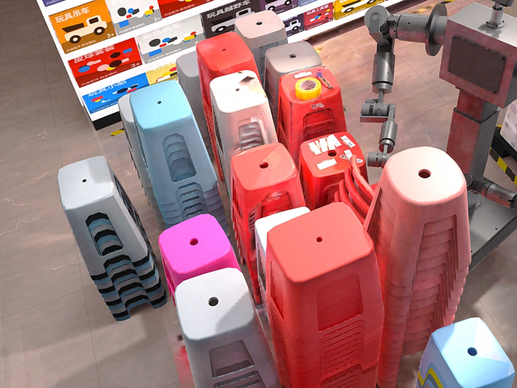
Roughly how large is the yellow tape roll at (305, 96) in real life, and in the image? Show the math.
Physical size ≈ 13.1 cm
Opposite edges: (295, 89), (321, 89)
Size in pixels = 321 - 295 = 26 px
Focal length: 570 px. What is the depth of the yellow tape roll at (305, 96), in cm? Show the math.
Depth = focal length * physical size / size in pixels = 570 * 13.1 / 26 = 287.2 cm
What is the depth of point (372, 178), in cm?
377.2
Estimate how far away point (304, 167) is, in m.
2.85
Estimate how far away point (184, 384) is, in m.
2.94
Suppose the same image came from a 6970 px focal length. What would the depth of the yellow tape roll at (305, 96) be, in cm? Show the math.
Depth = focal length * physical size / size in pixels = 6970 * 13.1 / 26 = 3511.8 cm
